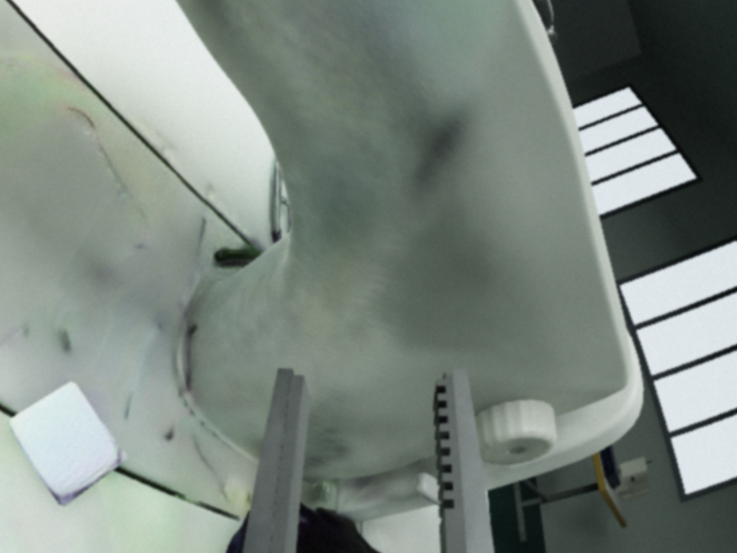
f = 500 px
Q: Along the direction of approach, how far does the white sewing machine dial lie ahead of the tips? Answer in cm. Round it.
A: 4
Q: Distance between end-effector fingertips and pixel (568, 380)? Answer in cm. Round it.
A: 13
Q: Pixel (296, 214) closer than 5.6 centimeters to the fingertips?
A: No
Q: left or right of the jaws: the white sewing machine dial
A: right
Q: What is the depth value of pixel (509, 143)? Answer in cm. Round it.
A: 13
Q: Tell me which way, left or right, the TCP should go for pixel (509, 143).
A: right
